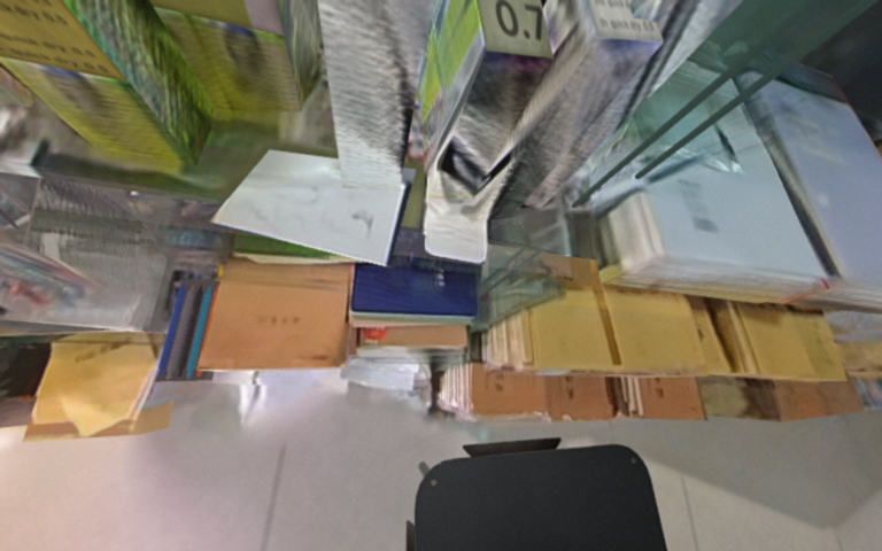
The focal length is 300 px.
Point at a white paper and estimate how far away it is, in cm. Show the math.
Pixel: (247, 207)
Endpoints: (232, 194), (398, 236)
Apparent size = sqrt((398 - 232)^2 + (236 - 194)^2) = 171 px
True size ≈ 12.0 cm
Depth = focal length * true size / apparent size = 300 * 12.0 / 171 = 21.1 cm
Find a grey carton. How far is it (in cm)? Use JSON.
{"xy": [366, 60], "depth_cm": 13.8}
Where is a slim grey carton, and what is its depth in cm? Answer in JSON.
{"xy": [585, 36], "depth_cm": 12.2}
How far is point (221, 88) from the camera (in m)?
0.21
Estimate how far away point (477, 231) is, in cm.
24.5
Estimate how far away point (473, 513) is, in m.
0.56
